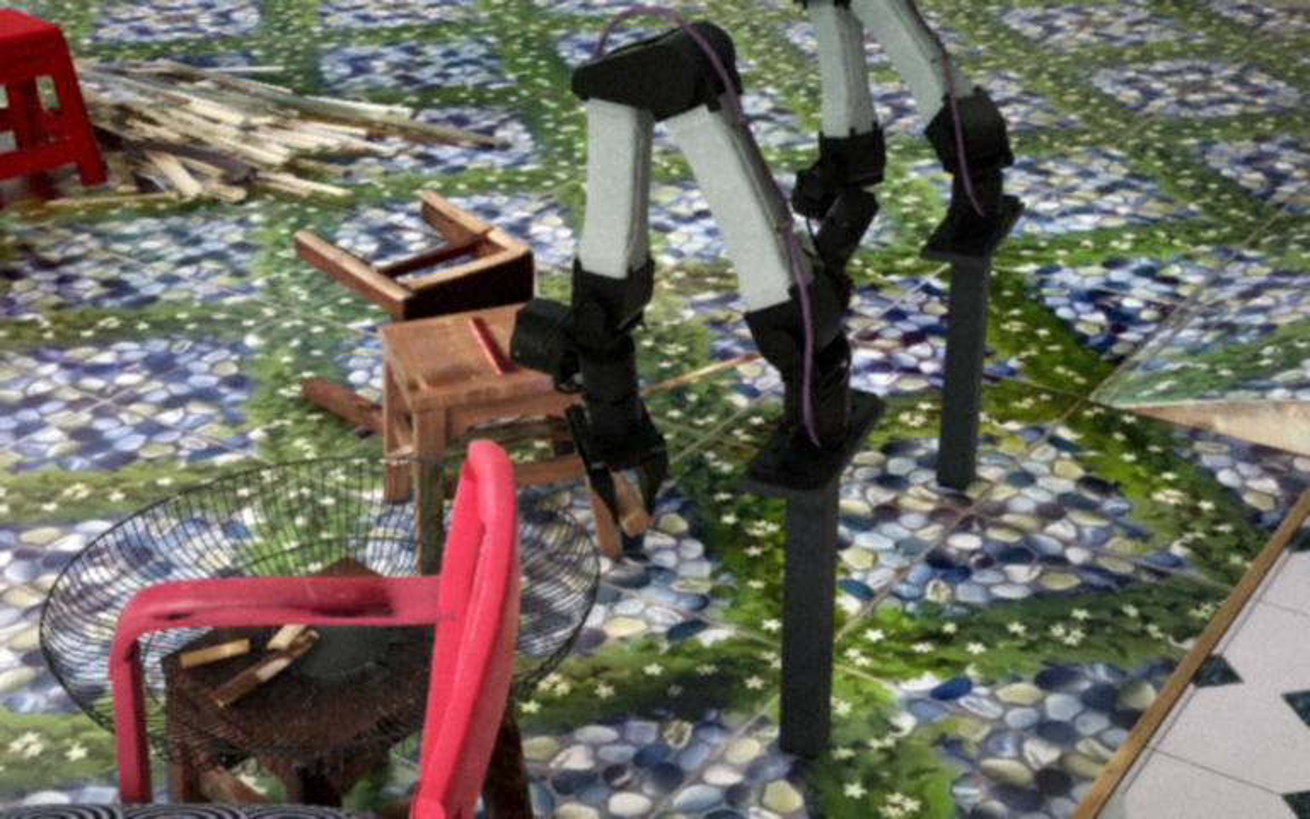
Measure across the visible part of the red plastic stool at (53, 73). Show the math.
Real span ≈ 26.6 cm
Endpoints: (53, 23), (53, 166)
Span in the image = 166 − 23 = 143 px
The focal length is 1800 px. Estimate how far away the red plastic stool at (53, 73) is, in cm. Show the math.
Depth = focal length × real span ÷ span in the image = 1800 × 26.6 ÷ 143 = 334.8 cm
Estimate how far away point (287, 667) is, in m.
1.589
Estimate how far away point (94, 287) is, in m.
3.021
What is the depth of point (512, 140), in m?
3.712
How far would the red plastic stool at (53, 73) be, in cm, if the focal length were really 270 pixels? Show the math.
Depth = focal length × real span ÷ span in the image = 270 × 26.6 ÷ 143 = 50.2 cm
